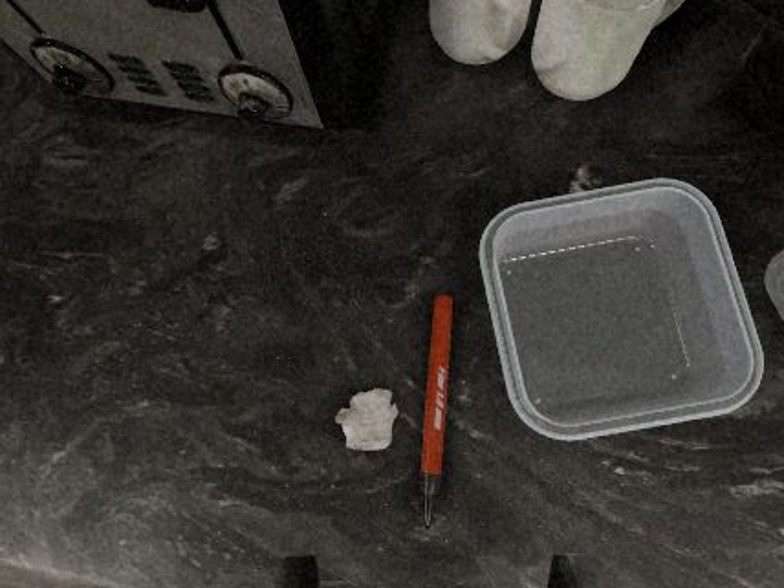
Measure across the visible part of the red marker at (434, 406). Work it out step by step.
Actual size ≈ 15.8 cm
Edges: (426, 529), (443, 295)
Size in pixels = √((443 - 426)² + (529 - 295)²) = 235 px
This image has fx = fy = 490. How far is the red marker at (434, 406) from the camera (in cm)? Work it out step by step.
Distance = focal length · actual size / size in pixels = 490 · 15.8 / 235 = 32.9 cm
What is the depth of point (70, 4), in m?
0.301
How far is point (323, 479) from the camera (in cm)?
34.3
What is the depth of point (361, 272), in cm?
37.1
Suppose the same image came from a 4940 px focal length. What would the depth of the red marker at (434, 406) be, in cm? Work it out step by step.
Distance = focal length · actual size / size in pixels = 4940 · 15.8 / 235 = 332.1 cm
